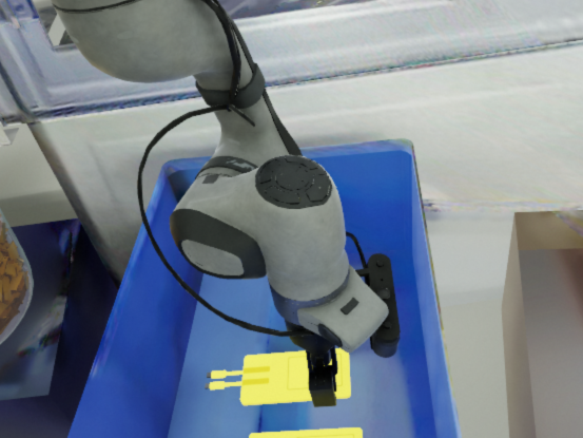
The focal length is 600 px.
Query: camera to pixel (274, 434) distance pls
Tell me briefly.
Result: The distance between the lens and pixel (274, 434) is 0.761 m.
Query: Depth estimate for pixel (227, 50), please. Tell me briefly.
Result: In camera coordinates, pixel (227, 50) has a depth of 0.526 m.
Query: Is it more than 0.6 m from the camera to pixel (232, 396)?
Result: Yes.
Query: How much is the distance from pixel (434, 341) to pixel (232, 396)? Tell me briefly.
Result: Pixel (434, 341) and pixel (232, 396) are 0.306 m apart.
